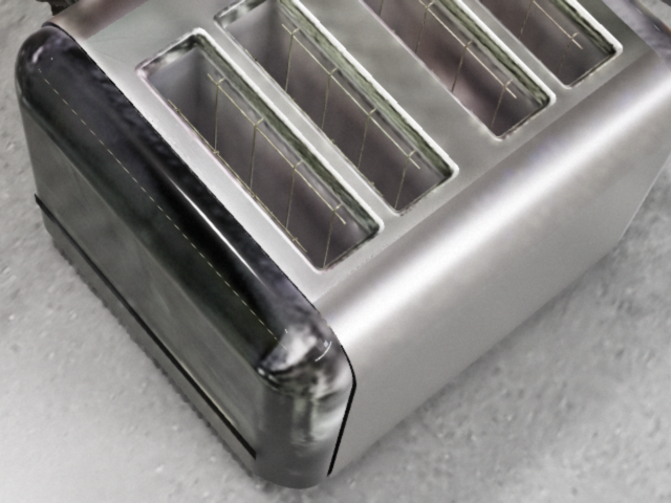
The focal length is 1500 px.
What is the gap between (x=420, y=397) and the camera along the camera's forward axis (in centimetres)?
82.0

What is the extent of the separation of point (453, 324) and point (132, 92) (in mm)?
191

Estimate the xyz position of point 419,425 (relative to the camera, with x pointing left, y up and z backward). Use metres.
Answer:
(-0.048, -0.099, -0.845)

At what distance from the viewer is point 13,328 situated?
2.786 feet

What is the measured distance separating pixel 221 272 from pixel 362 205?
72 millimetres

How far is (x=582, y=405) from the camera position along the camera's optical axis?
0.860 metres

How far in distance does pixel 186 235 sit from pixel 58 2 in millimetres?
213

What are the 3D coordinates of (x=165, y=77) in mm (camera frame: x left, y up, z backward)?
(84, 86, -735)

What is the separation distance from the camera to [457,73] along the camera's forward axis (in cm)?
77.1

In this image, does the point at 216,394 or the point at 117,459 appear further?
the point at 117,459

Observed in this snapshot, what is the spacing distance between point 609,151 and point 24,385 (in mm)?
347

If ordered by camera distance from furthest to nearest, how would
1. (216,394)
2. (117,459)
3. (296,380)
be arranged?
1. (117,459)
2. (216,394)
3. (296,380)

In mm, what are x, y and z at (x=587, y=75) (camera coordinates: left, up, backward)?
(-124, 86, -734)

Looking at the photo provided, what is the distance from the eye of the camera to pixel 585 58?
0.769m

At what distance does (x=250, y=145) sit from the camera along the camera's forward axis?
2.482ft

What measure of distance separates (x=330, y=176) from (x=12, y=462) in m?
0.257

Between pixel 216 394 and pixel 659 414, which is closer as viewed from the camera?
pixel 216 394

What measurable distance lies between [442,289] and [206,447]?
204mm

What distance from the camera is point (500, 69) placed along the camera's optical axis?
74.7cm

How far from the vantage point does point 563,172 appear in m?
0.717

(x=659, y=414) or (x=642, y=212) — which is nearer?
(x=659, y=414)

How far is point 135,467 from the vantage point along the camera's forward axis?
2.691 feet

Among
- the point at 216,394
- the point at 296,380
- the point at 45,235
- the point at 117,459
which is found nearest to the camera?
the point at 296,380
